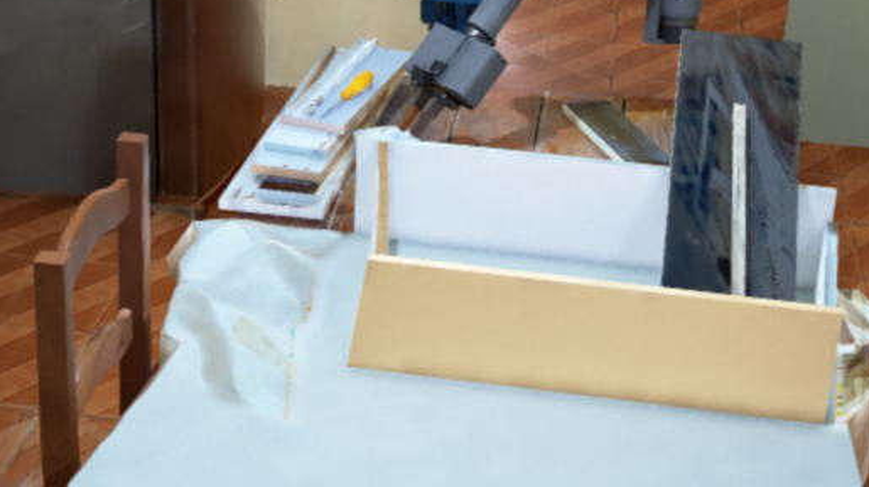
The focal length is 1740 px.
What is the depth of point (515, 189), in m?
2.337
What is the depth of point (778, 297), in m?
2.121
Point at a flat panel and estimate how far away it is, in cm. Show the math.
Pixel: (716, 228)
Edge pixels: (671, 159), (797, 170)
Apparent size = √((797 − 671)² + (170 − 159)²) = 126 px
True size ≈ 16.3 cm
Distance = focal length × true size / apparent size = 1740 × 16.3 / 126 = 225.1 cm
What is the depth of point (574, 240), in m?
2.355
